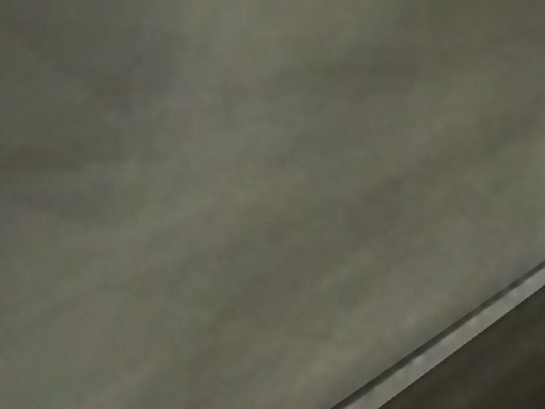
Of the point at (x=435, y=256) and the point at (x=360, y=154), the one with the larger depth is the point at (x=435, y=256).
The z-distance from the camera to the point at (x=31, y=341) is 0.101 metres.
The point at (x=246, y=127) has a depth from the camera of 0.116 metres.
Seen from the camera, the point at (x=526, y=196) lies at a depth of 0.209 metres.
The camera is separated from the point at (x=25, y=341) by 0.100 metres.
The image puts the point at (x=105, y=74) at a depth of 0.093 metres.
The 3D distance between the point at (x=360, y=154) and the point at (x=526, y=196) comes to 0.090 metres.
